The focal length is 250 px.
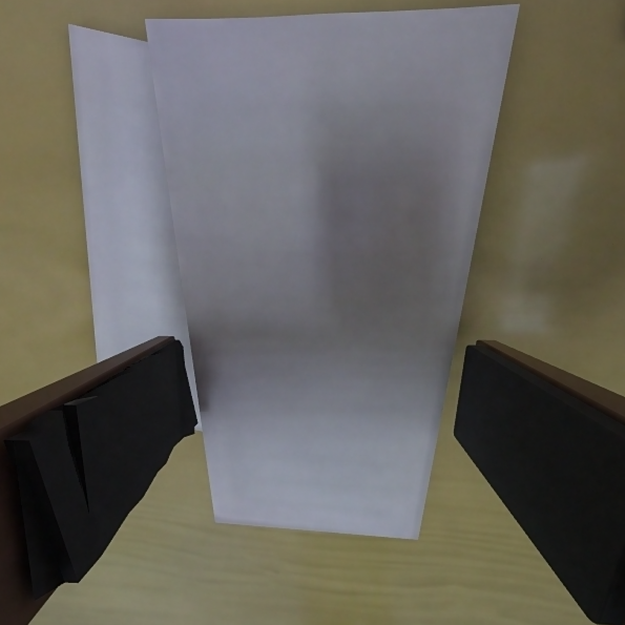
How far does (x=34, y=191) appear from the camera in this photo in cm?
8.9

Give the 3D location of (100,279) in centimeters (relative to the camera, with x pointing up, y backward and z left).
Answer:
(1.2, -9.5, 8.2)

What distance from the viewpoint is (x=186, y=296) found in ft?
0.212

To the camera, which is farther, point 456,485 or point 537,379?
point 456,485

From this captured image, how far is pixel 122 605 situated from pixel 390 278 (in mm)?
272

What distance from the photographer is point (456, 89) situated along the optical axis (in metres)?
0.051

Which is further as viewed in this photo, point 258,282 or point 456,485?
point 456,485

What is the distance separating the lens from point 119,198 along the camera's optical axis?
3.38 inches

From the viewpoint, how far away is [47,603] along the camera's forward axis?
17.0 centimetres

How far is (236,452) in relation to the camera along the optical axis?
78 millimetres

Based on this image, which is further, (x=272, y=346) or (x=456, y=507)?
(x=456, y=507)

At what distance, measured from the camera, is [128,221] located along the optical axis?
0.088 metres

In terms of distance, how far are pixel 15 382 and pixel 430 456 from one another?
0.589ft

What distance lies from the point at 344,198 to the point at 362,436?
2.56 inches

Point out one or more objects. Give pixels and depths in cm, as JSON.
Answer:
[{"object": "white paper slip", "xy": [330, 418], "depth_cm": 7.3}]

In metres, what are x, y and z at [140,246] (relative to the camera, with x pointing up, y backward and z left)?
(0.024, -0.090, 0.063)

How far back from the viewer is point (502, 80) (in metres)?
0.050
